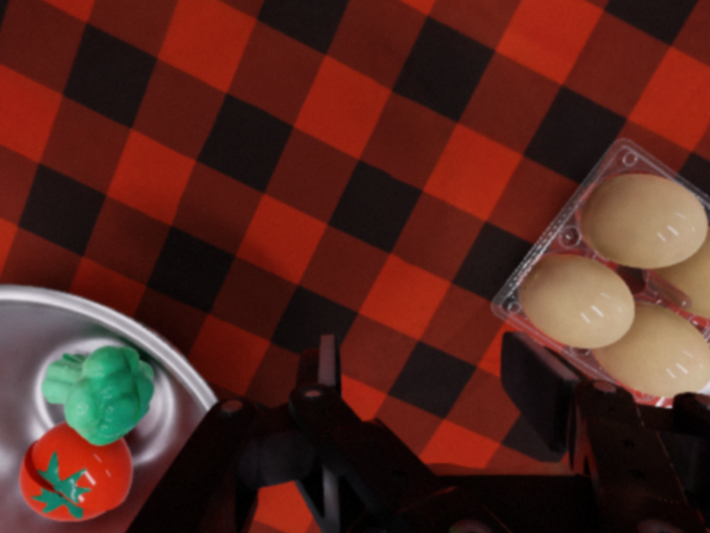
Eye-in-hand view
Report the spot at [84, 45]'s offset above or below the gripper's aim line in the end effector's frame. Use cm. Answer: 12.7 cm up.
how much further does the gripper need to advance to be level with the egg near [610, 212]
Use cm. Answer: 5.5 cm.
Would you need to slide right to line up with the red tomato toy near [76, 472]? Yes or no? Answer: No.
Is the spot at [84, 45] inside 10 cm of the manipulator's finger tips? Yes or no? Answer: No.
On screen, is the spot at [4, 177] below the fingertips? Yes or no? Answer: No.
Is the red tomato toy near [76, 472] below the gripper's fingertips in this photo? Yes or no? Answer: Yes.
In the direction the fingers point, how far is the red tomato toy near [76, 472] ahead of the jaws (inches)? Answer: 2.3 in.
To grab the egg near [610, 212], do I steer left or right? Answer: Right.
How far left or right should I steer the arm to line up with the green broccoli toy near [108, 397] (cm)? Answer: 14.5 cm to the left.
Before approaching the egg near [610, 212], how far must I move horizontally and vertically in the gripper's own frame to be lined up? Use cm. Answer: 9.8 cm to the right, 4.5 cm up.
